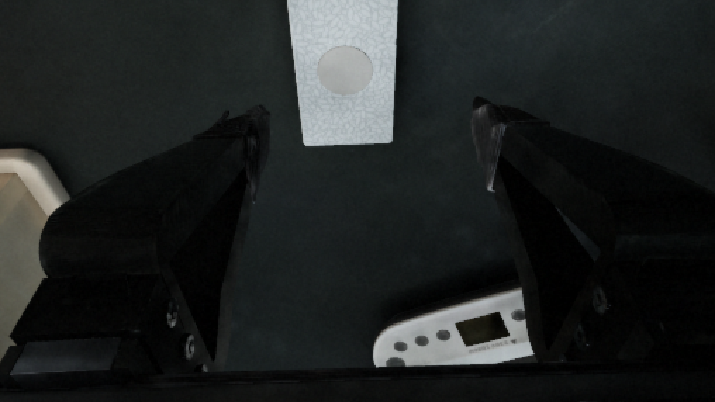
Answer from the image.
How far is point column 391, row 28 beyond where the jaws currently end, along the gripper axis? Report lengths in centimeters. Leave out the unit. 2.1
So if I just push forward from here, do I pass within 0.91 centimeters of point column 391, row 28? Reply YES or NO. NO
